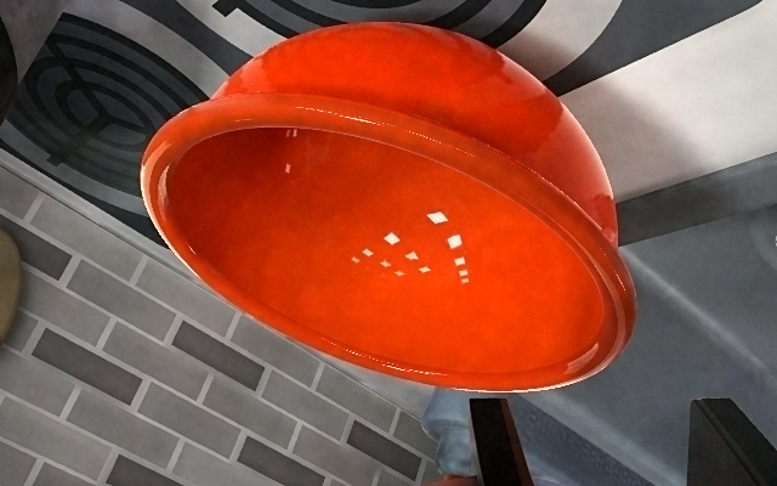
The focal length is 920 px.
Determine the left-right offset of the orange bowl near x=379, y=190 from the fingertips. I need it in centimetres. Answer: 4.1 cm left
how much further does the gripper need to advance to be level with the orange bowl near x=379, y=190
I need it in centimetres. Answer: around 8.7 cm
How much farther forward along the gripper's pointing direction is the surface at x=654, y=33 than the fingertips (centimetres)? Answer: around 3.6 cm
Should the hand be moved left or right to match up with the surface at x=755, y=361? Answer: right
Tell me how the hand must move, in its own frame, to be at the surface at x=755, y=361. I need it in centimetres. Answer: 12.7 cm right, then 7.1 cm down, then 24.8 cm forward
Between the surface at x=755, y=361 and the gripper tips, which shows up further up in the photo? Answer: the surface at x=755, y=361
